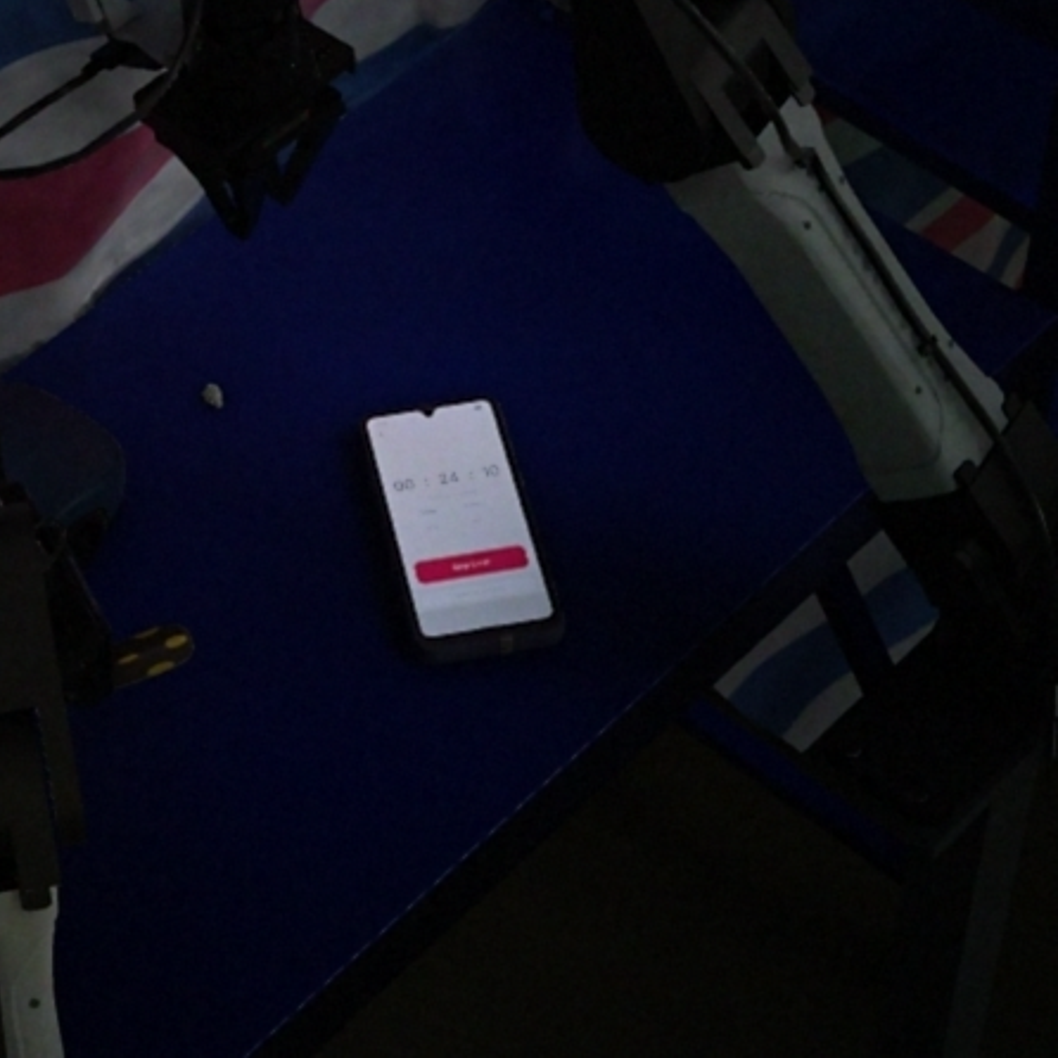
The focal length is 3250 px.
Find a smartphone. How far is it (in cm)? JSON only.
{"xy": [461, 487], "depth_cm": 172.4}
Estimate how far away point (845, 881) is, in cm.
242.3
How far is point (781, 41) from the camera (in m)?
1.46
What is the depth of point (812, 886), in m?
2.42
